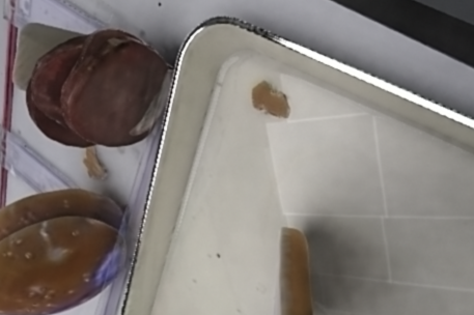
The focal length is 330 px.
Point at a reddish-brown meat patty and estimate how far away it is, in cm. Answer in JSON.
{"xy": [92, 96], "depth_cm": 16.6}
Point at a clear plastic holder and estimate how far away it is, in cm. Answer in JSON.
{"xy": [44, 10], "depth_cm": 23.9}
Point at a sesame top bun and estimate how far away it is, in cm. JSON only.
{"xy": [53, 262], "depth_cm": 20.8}
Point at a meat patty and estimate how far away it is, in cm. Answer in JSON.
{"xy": [49, 66], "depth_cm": 15.9}
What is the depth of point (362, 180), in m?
0.169
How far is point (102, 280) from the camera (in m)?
0.241
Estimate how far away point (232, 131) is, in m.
0.195
